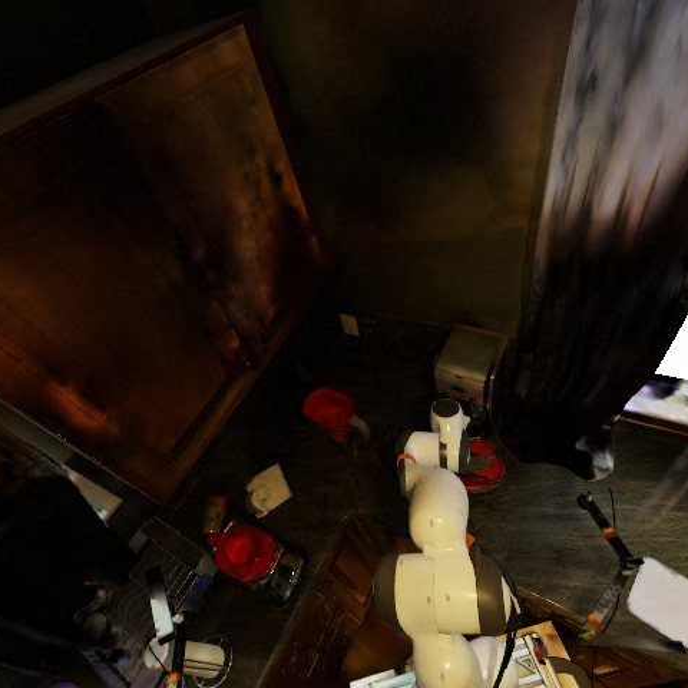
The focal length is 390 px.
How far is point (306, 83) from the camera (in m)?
1.008
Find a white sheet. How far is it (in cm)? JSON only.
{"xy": [680, 601], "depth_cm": 98.5}
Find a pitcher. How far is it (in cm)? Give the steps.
Position in the image: (337, 407)
Opposite edges: (317, 388), (354, 454)
Apparent size = sqrt((354 - 317)^2 + (454 - 388)^2) = 76 px
Actual size: about 28.4 cm
Depth = focal length * actual size / apparent size = 390 * 28.4 / 76 = 145.7 cm
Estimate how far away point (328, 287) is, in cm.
157.6
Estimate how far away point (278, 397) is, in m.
1.775
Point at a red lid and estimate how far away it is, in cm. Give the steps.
Position in the image: (251, 549)
Opposite edges: (216, 563), (273, 541)
Apparent size = sqrt((273 - 216)^2 + (563 - 541)^2) = 61 px
Actual size: about 18.0 cm
Depth = focal length * actual size / apparent size = 390 * 18.0 / 61 = 115.1 cm
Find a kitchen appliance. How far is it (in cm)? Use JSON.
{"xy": [291, 564], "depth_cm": 118.9}
